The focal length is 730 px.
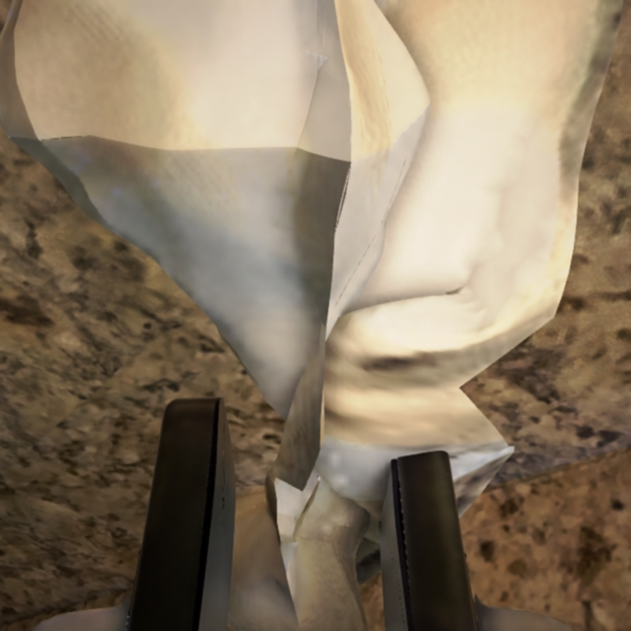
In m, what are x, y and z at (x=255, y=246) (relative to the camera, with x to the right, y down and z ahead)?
(-0.005, -0.006, 0.068)

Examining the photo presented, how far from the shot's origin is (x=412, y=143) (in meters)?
0.074

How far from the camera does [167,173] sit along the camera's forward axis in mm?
66

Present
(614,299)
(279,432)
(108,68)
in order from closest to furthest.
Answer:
(108,68) → (614,299) → (279,432)

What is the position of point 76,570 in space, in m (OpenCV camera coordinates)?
(-0.114, 0.121, 0.349)

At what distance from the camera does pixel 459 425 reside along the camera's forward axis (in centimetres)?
8.3

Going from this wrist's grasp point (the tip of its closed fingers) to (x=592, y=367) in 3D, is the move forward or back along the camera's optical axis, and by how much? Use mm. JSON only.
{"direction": "forward", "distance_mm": 158}

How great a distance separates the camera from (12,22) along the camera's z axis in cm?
7.1

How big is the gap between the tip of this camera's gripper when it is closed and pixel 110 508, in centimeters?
24.2

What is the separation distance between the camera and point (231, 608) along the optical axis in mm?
101

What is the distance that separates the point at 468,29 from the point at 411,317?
0.032 metres

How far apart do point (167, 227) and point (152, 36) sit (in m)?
0.019

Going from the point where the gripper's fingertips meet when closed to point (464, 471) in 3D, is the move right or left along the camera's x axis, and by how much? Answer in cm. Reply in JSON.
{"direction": "right", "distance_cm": 2.0}

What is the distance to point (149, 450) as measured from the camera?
11.31 inches

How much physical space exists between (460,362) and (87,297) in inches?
7.06

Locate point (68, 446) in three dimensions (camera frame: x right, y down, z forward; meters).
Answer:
(-0.096, 0.051, 0.286)

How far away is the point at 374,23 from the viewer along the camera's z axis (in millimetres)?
65

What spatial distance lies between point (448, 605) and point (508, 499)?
23.8cm

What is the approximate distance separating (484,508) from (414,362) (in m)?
0.238

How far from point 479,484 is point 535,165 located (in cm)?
4.3

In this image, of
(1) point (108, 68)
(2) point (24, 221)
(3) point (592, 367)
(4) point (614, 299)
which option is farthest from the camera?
(3) point (592, 367)

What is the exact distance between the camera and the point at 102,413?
273mm

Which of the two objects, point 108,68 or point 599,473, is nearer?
point 108,68

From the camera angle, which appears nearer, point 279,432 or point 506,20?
point 506,20

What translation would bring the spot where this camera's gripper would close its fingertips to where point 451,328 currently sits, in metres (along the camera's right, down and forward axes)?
(0.016, -0.015, -0.019)

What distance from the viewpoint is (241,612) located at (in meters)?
0.097

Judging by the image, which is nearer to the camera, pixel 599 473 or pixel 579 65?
pixel 579 65
